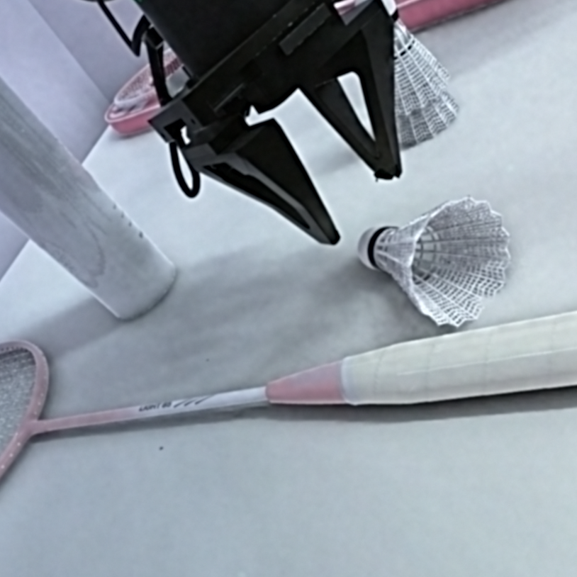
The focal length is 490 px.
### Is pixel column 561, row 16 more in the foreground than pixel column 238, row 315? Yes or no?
no

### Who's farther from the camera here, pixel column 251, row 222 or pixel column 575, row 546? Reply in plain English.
Pixel column 251, row 222, I'd say.

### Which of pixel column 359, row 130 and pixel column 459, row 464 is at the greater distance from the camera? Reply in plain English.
Pixel column 359, row 130 is deeper.

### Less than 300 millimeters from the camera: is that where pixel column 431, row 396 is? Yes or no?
yes

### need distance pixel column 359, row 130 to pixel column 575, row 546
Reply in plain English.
Somewhere around 204 millimeters.

